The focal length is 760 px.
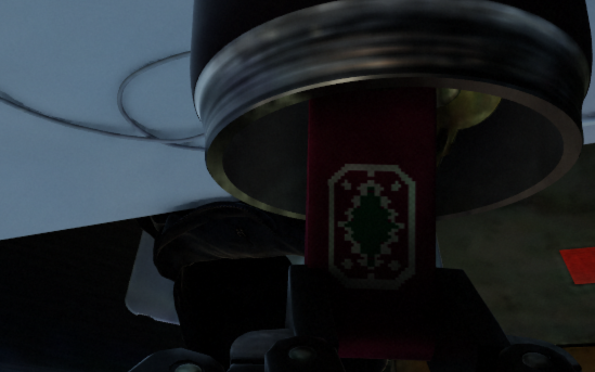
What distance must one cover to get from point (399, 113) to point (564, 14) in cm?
4.1

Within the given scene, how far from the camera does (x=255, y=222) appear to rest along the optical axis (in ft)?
2.73

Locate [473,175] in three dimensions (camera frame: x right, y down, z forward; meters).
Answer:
(0.043, -0.003, 0.189)

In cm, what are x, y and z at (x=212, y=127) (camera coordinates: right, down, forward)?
(-1.7, -1.2, 14.9)

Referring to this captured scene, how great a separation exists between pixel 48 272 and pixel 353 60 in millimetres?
1925

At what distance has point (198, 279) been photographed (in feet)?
3.55

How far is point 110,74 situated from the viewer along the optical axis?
54.7 cm

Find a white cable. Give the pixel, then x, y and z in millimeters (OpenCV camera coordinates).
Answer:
(134, 74), at (-117, -80, 539)

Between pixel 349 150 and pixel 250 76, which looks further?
pixel 349 150

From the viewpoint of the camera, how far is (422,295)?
6.44 inches

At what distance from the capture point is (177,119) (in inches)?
24.27

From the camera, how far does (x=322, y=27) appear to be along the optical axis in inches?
5.16

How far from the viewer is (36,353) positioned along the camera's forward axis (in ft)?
6.04

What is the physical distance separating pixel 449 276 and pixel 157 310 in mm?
993

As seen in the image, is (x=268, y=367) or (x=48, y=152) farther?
(x=48, y=152)

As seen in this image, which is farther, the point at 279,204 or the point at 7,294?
the point at 7,294

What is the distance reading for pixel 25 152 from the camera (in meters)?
0.68

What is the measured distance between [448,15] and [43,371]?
1902mm
